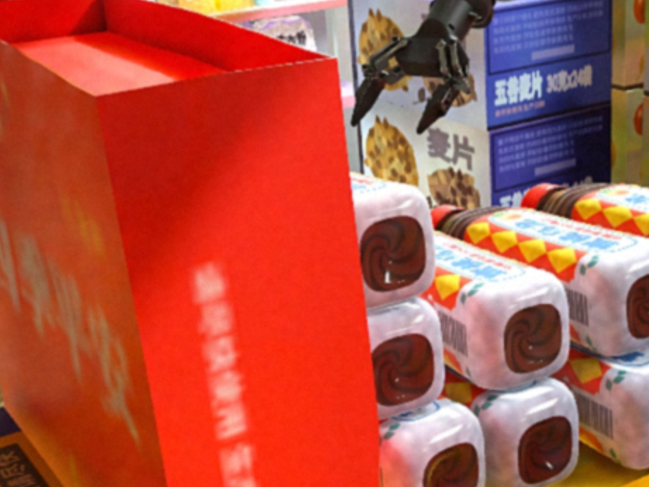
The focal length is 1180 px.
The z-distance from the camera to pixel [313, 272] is 47.2 centimetres.
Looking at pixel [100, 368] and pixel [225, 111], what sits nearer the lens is pixel [225, 111].
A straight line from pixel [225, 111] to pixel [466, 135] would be 172.5 centimetres long.
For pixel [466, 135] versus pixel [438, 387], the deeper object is pixel [466, 135].
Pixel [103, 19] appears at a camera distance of 68.5 centimetres.
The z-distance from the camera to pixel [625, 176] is 229.3 centimetres.
